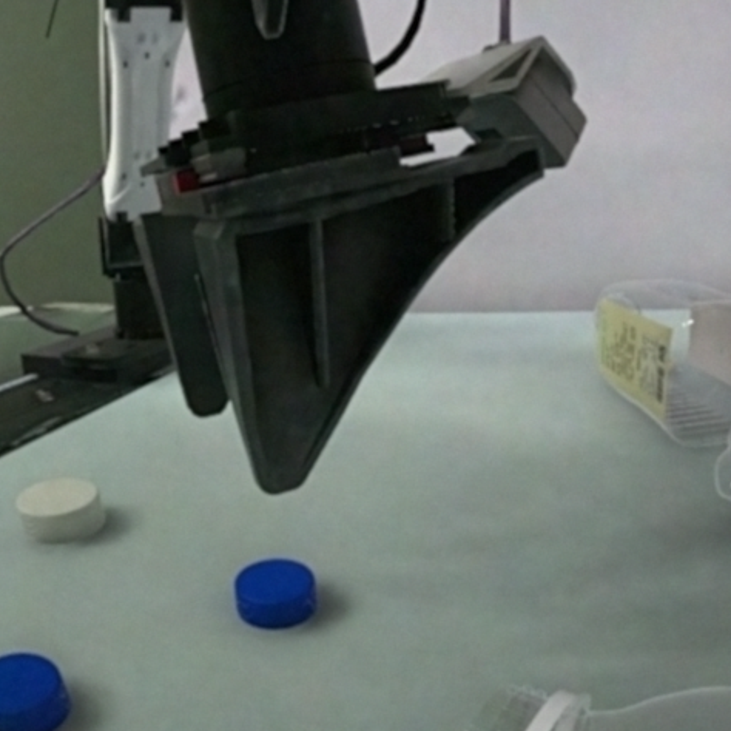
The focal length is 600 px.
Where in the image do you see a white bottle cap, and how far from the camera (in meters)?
(67, 509), 0.248 meters

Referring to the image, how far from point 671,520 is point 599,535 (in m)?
0.037

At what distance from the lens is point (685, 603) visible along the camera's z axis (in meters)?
0.190

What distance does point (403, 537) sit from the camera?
0.260 metres

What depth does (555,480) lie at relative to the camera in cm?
30.1

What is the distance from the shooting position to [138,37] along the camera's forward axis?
36.9 centimetres

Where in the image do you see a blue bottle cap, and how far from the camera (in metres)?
[33, 690], 0.143 metres

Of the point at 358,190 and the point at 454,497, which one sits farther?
the point at 454,497

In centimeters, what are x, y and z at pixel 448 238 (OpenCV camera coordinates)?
(2.2, -3.3, 15.6)

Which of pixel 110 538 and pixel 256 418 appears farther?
pixel 110 538

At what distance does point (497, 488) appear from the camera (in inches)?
11.79

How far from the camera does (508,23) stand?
26.2 centimetres

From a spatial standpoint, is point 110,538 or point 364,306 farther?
point 110,538

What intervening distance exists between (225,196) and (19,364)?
1.872 feet

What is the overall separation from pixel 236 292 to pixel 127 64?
360 millimetres

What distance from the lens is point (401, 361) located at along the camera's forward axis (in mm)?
549

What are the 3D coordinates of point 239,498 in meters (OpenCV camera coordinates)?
(-0.063, 0.069, 0.300)

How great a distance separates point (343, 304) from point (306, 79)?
64mm

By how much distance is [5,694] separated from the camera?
0.138 metres
